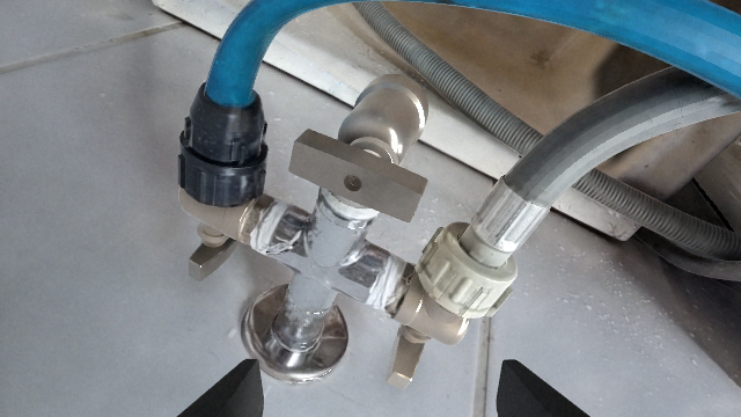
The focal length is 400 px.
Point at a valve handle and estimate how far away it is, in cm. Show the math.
Pixel: (412, 351)
Edges: (394, 386), (409, 341)
Apparent span = sqrt((409 - 394)^2 + (386 - 341)^2) = 47 px
Actual span ≈ 2.0 cm
Depth = focal length * actual span / apparent span = 400 * 2.0 / 47 = 17.0 cm
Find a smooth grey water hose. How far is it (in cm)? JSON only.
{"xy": [616, 121], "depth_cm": 11.3}
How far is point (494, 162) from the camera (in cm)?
40.1
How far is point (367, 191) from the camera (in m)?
0.112
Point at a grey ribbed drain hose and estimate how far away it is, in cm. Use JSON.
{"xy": [478, 104], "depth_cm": 38.7}
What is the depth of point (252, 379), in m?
0.084
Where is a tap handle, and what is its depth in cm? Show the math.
Pixel: (320, 166)
Edges: (293, 147), (420, 202)
Apparent span = sqrt((420 - 293)^2 + (202 - 147)^2) = 138 px
Actual span ≈ 3.8 cm
Depth = focal length * actual span / apparent span = 400 * 3.8 / 138 = 11.0 cm
